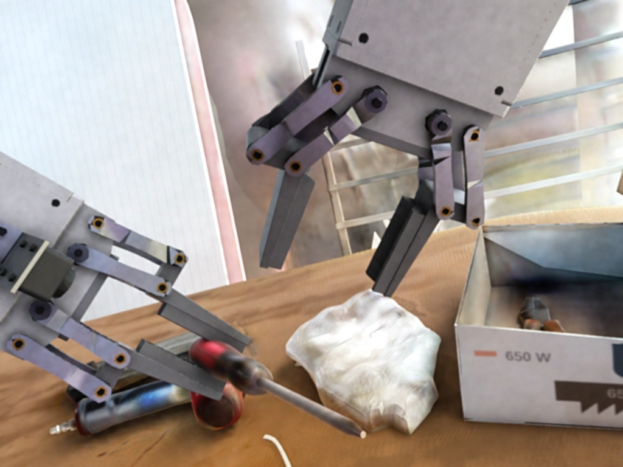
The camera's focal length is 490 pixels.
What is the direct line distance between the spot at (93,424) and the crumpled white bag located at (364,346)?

0.314m

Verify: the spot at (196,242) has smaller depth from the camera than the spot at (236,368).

no

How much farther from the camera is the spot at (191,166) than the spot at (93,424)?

0.775m

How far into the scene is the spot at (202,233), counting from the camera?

1.329m

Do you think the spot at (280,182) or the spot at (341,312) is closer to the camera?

the spot at (280,182)

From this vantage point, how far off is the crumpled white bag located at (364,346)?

0.566m

